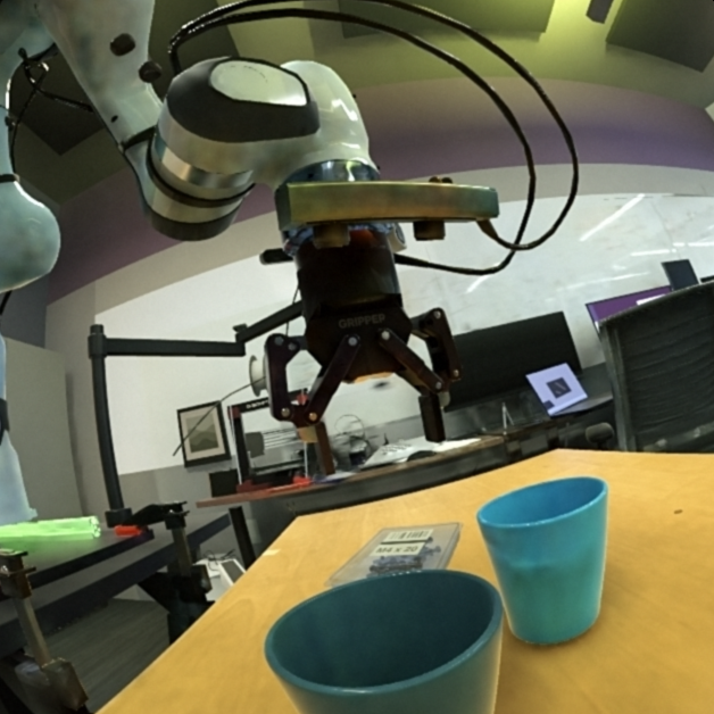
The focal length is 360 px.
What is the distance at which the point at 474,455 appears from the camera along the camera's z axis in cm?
190.3

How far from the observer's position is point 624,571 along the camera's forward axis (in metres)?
0.175

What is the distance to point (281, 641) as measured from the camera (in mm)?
95

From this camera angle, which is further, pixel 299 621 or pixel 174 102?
pixel 174 102

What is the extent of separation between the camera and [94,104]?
0.226 metres

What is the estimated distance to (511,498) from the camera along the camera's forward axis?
0.209 m

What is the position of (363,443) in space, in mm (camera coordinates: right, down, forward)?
(33, 441, 1806)

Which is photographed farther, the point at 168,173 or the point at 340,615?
the point at 168,173

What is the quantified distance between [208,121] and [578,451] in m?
0.762

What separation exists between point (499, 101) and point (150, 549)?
48.1 centimetres

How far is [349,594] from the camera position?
0.418ft

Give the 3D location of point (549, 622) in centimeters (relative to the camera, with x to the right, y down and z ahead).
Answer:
(10.3, 13.6, 13.5)

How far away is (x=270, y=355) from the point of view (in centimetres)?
23.5

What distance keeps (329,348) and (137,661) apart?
6.164ft

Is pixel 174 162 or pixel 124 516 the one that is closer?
pixel 174 162

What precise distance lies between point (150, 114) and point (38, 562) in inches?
17.11

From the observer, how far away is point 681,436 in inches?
29.02
